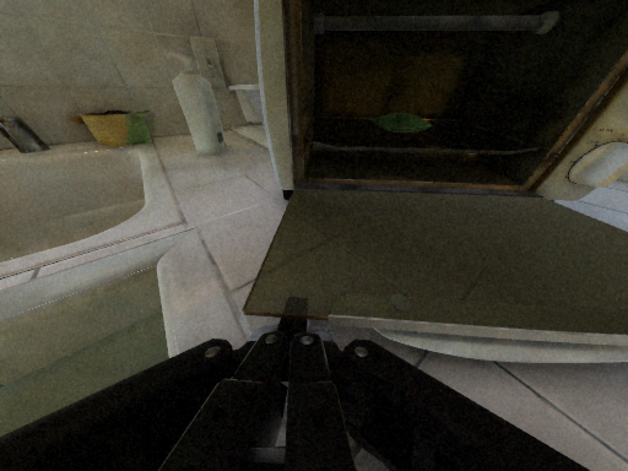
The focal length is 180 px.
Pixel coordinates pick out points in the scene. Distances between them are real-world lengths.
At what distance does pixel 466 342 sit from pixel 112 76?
2.716 feet

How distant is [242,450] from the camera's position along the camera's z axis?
3.4 centimetres

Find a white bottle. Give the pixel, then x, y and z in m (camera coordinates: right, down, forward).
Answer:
(207, 144), at (-0.231, -0.199, 0.398)

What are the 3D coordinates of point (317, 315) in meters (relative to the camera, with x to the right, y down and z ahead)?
(0.001, 0.036, 0.082)

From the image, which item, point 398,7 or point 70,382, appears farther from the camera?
point 398,7

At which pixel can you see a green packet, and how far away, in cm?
(406,124), 22.5 cm

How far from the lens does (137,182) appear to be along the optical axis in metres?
0.499

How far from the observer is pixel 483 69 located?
0.280m

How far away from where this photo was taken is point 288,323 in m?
0.083

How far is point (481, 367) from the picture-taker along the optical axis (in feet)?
0.336

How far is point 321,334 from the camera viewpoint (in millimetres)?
79

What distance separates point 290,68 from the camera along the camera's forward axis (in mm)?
162

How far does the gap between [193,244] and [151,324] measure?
0.106m

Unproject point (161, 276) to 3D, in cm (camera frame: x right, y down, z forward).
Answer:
(-12.4, 3.3, 14.9)

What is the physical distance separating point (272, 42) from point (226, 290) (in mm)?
199

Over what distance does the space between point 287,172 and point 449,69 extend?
12.89 inches

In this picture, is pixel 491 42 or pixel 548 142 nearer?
pixel 548 142

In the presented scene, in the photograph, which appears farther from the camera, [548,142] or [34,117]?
[34,117]

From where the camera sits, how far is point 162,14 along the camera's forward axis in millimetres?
461

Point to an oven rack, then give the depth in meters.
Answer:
(525,142), 0.212 meters
